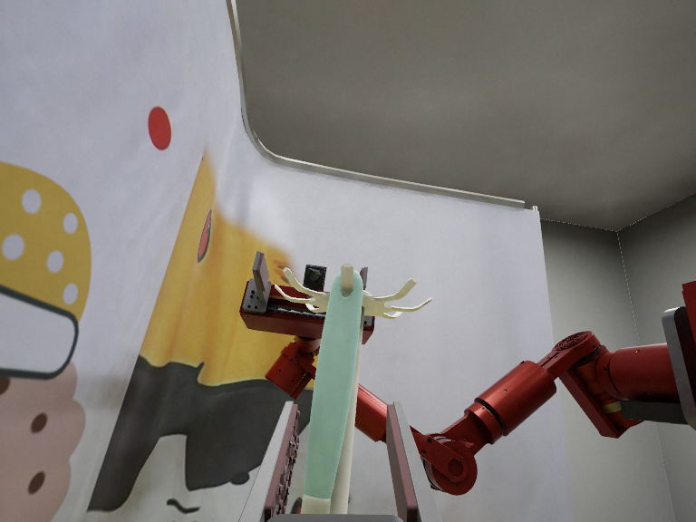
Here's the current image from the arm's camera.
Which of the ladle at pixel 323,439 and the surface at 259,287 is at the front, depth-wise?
the ladle at pixel 323,439
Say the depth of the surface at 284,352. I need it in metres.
roughly 0.57 m
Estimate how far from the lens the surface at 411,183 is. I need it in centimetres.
roughly 86 cm
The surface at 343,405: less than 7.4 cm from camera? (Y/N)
N
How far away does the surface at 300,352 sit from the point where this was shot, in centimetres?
roughly 57 cm
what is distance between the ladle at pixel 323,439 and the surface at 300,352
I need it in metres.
roughly 0.41 m
